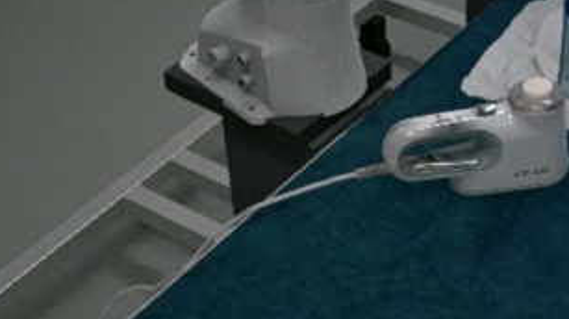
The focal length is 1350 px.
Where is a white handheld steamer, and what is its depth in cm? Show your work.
Pixel: (490, 162)
Opposite edges: (382, 153), (566, 128)
Size in pixels = sqrt((566 - 382)**2 + (153 - 128)**2) = 186 px
Actual size ~ 19.1 cm
Distance from the camera = focal length * actual size / size in pixels = 1350 * 19.1 / 186 = 138.6 cm
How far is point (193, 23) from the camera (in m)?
3.006
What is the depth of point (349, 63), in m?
1.488
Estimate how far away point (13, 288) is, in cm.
216.7
